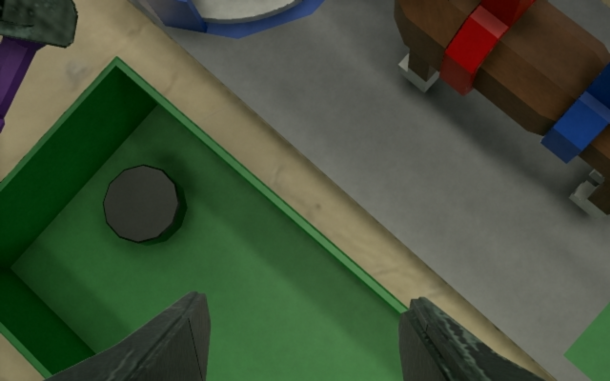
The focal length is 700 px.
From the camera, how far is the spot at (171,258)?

400 millimeters

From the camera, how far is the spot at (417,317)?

129 millimeters

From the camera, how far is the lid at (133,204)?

377 millimeters

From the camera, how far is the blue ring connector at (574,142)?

280 millimeters

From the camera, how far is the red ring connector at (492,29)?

278 millimeters

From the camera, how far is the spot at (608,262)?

366 millimeters

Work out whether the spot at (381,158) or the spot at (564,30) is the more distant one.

the spot at (381,158)

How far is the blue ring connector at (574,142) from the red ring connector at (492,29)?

56 millimeters

